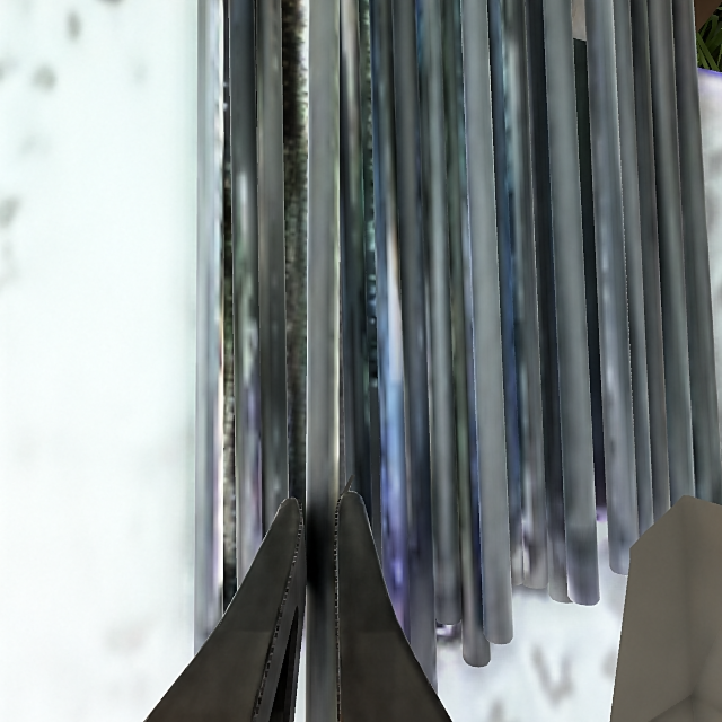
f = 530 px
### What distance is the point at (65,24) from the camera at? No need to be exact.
Around 15 cm.

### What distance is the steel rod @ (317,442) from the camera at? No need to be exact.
Around 11 cm.

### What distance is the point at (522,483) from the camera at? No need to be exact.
Around 13 cm.

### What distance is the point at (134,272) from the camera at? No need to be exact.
Around 14 cm.

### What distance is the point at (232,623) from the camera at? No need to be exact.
Around 8 cm.

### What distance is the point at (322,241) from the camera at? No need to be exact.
Around 11 cm.

